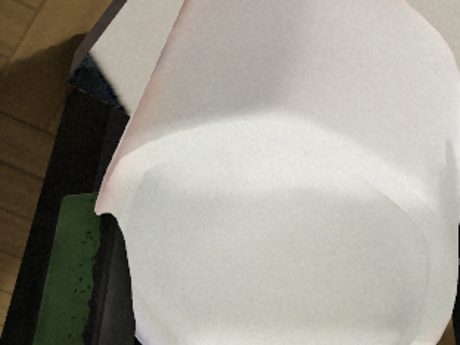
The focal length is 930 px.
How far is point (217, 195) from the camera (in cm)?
12.7
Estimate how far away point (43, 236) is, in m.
0.664
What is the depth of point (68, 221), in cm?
12.7
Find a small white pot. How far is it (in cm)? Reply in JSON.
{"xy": [263, 289], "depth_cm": 13.9}
